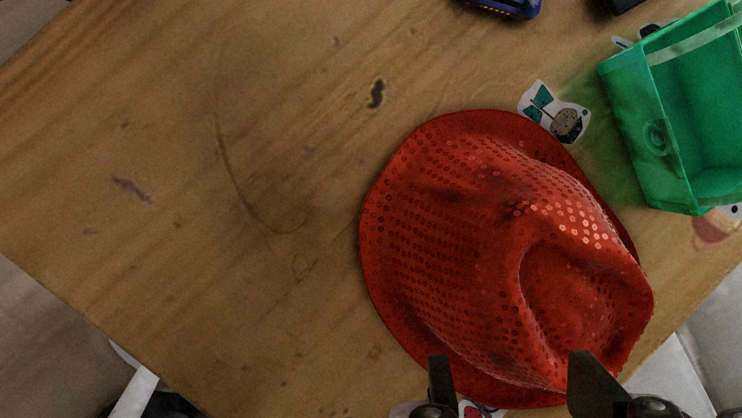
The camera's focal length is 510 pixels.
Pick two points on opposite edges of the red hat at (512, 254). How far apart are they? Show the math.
Actual span ≈ 18.5 cm
Edges: (396, 340), (597, 192)
Span in the image = sqrt((597 - 396)^2 + (340 - 192)^2) = 250 px
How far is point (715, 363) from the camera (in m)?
1.173
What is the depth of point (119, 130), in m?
0.332
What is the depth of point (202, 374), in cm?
37.3
